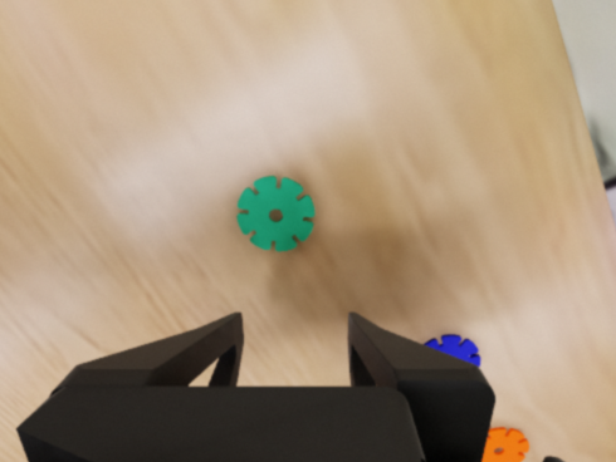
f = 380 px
Query: Guess how far the orange snowflake block seen at x=513, y=446 is from the lens.
Result: The orange snowflake block seen at x=513, y=446 sits 20.2cm from the camera.
Query: Estimate the camera's range to the spot at pixel x=187, y=96.
Result: The distance from the camera to the spot at pixel x=187, y=96 is 15.0cm.
Query: Tell me how far it is between the spot at pixel x=16, y=261 and the orange snowflake block seen at x=513, y=446.
Result: Taking depth into account, the spot at pixel x=16, y=261 and the orange snowflake block seen at x=513, y=446 are 26.9cm apart.
Query: What's the distance from my viewpoint to the green snowflake block seen at x=280, y=201?
Result: The green snowflake block seen at x=280, y=201 has a depth from the camera of 16.0cm.
Query: I need to know: is the spot at pixel x=265, y=310 over 33cm from the camera? Write 1 for yes and 0 for no.
Result: 0
Query: Find the distance between the spot at pixel x=453, y=450 and the camera.
Result: From the viewpoint of this photo, the spot at pixel x=453, y=450 is 7.8cm away.
